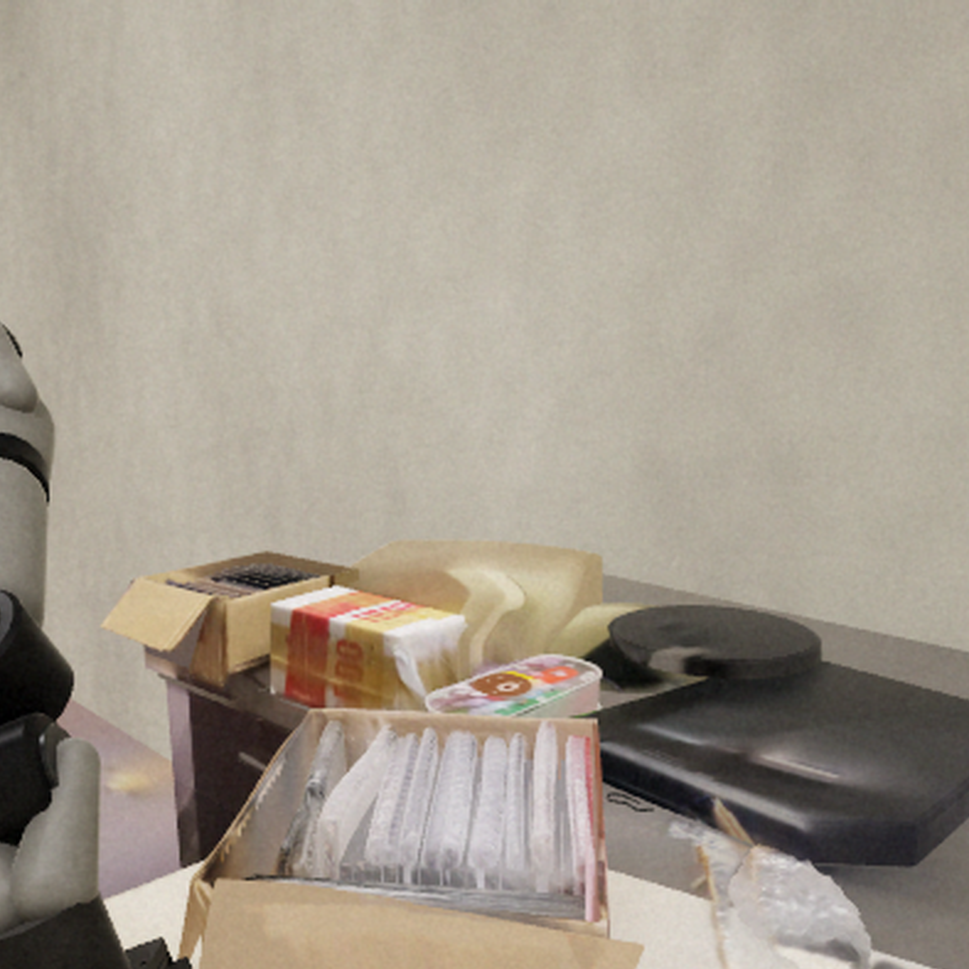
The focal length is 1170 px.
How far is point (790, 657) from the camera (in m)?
1.136
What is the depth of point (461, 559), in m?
1.377
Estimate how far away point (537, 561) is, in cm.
137.9
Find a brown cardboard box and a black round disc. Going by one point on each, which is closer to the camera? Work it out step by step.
Brown cardboard box: at (175, 618), depth ~ 125.3 cm
Black round disc: at (670, 652), depth ~ 113.8 cm
Depths: 113.8 < 125.3
Answer: black round disc
